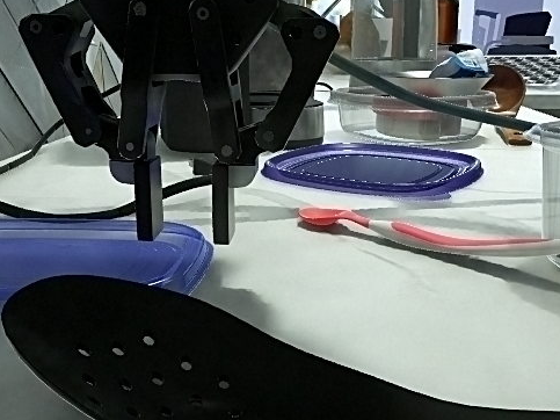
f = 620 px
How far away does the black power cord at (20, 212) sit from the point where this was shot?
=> I'd estimate 38.4 centimetres.
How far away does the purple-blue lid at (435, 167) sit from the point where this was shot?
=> I'd estimate 53.1 centimetres.
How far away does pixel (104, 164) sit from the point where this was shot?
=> I'd estimate 56.1 centimetres.
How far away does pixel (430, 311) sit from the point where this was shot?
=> I'd estimate 25.7 centimetres.
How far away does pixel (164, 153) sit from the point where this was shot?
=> I'd estimate 61.2 centimetres.
